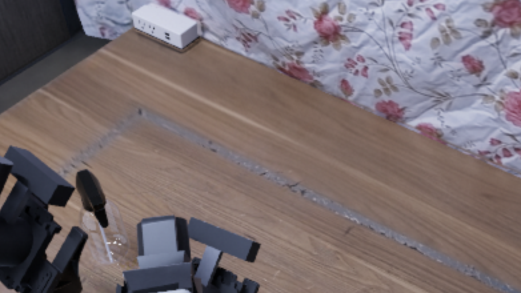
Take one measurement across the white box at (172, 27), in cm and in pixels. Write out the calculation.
True size ≈ 15.3 cm
Opposite edges: (134, 11), (197, 39)
Size in pixels = sqrt((197 - 134)^2 + (39 - 11)^2) = 69 px
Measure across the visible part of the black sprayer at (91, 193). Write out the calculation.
True size ≈ 8.6 cm
Opposite edges: (82, 170), (104, 227)
Size in pixels = sqrt((104 - 82)^2 + (227 - 170)^2) = 61 px
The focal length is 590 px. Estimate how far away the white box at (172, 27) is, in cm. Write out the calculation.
Distance from the camera = focal length * true size / size in pixels = 590 * 15.3 / 69 = 130.8 cm
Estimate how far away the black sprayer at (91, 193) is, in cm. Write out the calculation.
Distance from the camera = focal length * true size / size in pixels = 590 * 8.6 / 61 = 83.2 cm
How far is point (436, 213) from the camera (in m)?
1.046
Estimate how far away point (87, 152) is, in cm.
109.6
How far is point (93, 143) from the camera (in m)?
1.112
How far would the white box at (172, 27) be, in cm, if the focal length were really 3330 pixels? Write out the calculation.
Distance from the camera = focal length * true size / size in pixels = 3330 * 15.3 / 69 = 738.4 cm
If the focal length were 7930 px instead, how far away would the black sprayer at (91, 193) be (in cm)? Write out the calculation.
Distance from the camera = focal length * true size / size in pixels = 7930 * 8.6 / 61 = 1118.0 cm
